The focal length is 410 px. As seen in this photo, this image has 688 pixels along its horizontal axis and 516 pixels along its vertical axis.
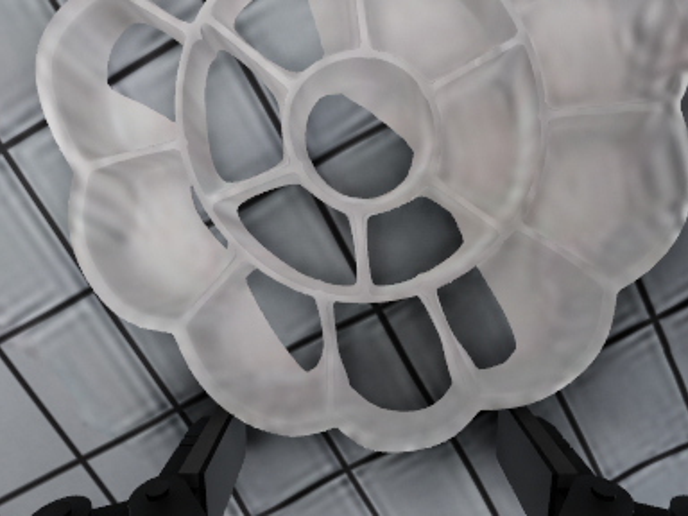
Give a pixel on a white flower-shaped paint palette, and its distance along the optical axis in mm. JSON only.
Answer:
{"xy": [581, 115], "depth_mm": 110}

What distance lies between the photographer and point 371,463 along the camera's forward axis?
14.2 centimetres

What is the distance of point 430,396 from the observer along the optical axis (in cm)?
13.3

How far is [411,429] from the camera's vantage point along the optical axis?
13.0 cm

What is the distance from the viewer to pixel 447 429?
12.6 cm

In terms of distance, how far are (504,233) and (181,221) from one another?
0.10m

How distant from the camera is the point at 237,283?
130 mm

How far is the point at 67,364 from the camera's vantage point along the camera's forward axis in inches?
5.36

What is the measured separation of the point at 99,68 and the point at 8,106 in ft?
0.10

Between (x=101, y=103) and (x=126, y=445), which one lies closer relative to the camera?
(x=101, y=103)

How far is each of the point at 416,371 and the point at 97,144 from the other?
0.388 ft

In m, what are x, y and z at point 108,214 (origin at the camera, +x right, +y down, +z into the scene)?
(-0.070, -0.013, 0.123)

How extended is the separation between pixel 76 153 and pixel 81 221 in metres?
0.02

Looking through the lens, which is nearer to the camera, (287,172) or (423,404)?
(287,172)

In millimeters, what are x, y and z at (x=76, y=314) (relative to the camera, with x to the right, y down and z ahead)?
(-87, 18, 133)

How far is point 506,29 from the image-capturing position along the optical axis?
0.11 meters

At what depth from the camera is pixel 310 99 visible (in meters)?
0.12
